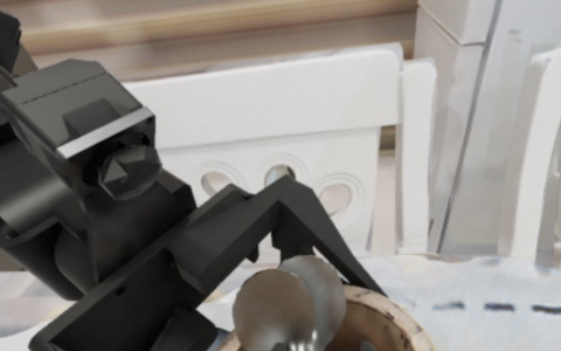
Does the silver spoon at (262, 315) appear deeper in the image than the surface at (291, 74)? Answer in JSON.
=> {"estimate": false}
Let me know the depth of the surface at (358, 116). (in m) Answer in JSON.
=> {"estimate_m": 0.286}
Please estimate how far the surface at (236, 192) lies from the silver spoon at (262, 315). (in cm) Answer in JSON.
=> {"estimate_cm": 6.1}
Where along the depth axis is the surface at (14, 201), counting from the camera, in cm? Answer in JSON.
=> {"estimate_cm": 16.3}
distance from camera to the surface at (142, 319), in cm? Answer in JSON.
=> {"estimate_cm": 14.5}
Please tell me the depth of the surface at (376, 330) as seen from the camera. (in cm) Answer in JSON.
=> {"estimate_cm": 14.0}
